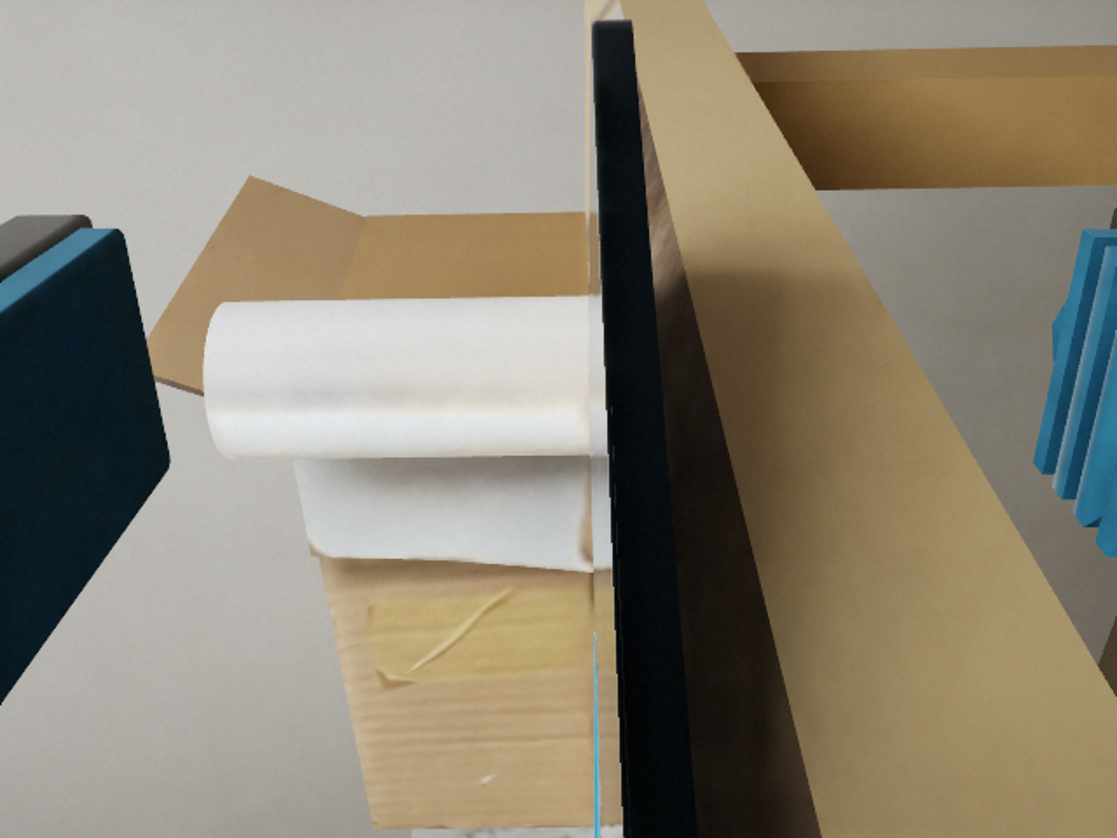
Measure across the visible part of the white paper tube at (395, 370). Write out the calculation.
Real span ≈ 4.5 cm
Endpoints: (395, 298), (397, 457)
Apparent span = √((397 - 395)² + (457 - 298)²) = 159 px
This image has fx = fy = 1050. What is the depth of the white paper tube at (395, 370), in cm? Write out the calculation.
Distance = focal length · real span / apparent span = 1050 · 4.5 / 159 = 29.7 cm
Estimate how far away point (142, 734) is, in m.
1.79
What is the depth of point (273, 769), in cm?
183.7
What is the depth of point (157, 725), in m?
1.78
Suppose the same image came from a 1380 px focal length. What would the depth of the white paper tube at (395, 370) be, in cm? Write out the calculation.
Distance = focal length · real span / apparent span = 1380 · 4.5 / 159 = 39.1 cm
